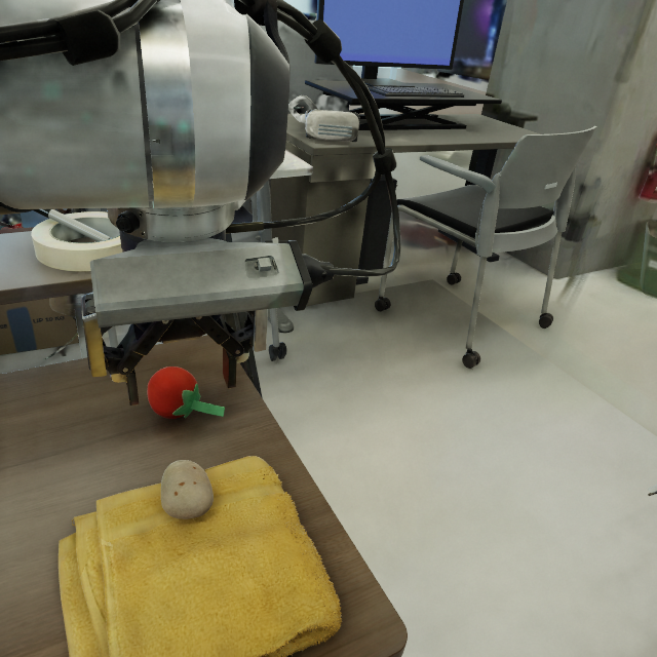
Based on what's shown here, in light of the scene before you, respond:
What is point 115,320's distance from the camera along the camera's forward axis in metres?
0.323

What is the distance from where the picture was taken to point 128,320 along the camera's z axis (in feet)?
1.074

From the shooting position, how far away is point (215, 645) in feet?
1.214

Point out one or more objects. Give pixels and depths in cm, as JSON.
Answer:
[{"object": "red tomato toy", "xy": [169, 399], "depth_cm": 56.0}, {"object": "marker", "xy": [80, 229], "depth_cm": 60.8}, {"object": "potato toy", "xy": [186, 500], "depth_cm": 43.2}, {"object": "side chair", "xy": [554, 159], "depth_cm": 177.4}]

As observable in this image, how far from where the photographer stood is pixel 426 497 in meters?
1.460

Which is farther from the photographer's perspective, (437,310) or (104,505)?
(437,310)

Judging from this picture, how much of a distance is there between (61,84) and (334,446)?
1.444m

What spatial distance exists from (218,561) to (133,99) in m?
0.327

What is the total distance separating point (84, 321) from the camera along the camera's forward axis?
15.95 inches

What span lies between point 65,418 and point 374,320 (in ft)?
5.625

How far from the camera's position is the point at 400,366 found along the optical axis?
1.962 meters

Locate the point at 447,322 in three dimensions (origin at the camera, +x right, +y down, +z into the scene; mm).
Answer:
(484, -23, 2265)

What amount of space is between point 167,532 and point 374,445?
1.207m

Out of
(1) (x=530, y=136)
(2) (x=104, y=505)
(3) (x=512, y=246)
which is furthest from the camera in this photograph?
(3) (x=512, y=246)

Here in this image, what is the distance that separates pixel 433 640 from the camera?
3.727 feet

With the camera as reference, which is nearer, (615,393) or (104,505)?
(104,505)

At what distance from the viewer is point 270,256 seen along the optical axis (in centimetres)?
36.2

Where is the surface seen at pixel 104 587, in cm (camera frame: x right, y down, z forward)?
(-16.4, 19.0, 40.7)
